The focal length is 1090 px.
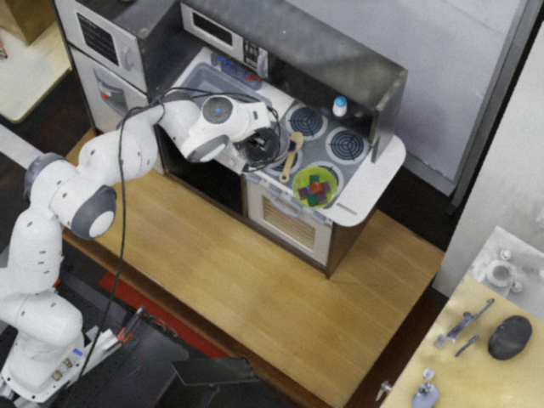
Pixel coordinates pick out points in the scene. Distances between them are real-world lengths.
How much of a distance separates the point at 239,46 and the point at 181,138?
0.366 metres

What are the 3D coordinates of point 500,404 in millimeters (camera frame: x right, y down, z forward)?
(465, 408, 2225)

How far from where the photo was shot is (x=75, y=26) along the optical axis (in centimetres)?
289.5

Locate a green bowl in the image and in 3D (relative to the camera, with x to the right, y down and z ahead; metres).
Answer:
[326,176], at (0.147, -0.074, 2.924)

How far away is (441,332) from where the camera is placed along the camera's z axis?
2284 millimetres

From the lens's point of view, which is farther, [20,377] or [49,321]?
[20,377]

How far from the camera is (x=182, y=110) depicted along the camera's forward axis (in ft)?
8.389

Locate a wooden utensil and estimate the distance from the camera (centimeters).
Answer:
(299,139), 298.6 centimeters

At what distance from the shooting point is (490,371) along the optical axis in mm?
2251

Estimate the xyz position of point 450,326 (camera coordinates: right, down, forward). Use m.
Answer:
(0.373, 0.258, 2.289)

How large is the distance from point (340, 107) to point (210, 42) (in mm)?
397

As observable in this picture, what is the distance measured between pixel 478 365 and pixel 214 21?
1095 mm

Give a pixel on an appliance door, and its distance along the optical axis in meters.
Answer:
(78, 29), 2.894 meters

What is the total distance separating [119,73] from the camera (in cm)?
296.7

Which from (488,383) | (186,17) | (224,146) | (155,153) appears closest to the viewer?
(488,383)

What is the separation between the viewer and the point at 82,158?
2.295 meters

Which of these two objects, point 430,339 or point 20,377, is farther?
point 20,377

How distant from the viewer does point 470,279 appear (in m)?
2.331

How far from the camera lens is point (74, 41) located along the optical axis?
2.990 meters

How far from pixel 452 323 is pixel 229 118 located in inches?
26.99
